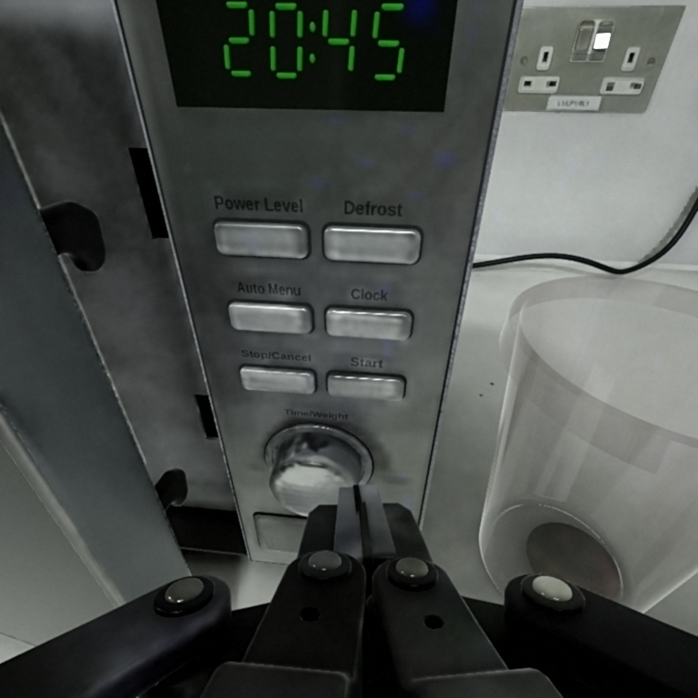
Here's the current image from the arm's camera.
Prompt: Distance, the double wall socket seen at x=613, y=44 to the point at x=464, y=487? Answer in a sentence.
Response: They're about 17.6 in apart.

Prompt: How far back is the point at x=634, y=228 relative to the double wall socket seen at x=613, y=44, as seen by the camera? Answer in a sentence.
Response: The gap is 3.7 in.

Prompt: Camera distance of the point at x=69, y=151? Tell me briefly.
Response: Somewhere near 4.5 in.

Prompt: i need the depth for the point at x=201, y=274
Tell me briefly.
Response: Somewhere near 4.2 in.

